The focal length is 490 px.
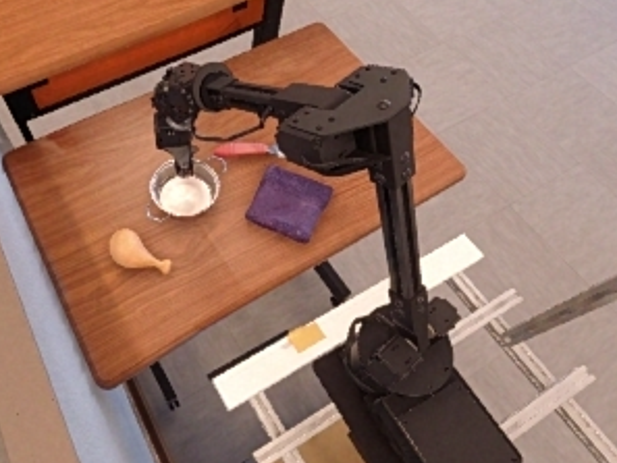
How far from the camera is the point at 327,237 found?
719 mm

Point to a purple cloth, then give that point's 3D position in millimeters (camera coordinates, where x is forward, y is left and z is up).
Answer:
[296,202], at (716, 31, 44)

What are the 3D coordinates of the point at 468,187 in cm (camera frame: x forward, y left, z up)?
(160.3, -44.2, 13.6)

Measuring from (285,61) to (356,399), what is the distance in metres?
0.571

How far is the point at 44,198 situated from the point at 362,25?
1.514m

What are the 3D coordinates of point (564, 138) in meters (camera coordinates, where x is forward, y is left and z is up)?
(1.769, -0.770, 0.306)

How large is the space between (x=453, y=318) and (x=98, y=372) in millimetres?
409

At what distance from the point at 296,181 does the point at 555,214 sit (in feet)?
3.727

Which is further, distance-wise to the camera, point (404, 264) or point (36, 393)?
point (404, 264)

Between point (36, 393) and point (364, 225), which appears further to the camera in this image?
point (364, 225)

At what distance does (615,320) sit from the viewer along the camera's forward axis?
1488 millimetres

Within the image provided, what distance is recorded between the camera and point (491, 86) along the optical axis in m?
1.827

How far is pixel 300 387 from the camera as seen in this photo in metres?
1.220

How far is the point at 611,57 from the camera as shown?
78.70 inches

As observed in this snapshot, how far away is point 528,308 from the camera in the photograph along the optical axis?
4.764 ft

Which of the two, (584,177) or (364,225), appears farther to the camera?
(584,177)

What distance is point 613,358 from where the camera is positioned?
1435mm

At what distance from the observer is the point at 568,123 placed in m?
1.804

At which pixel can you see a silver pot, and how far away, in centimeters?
(192, 206), 69.4 centimeters
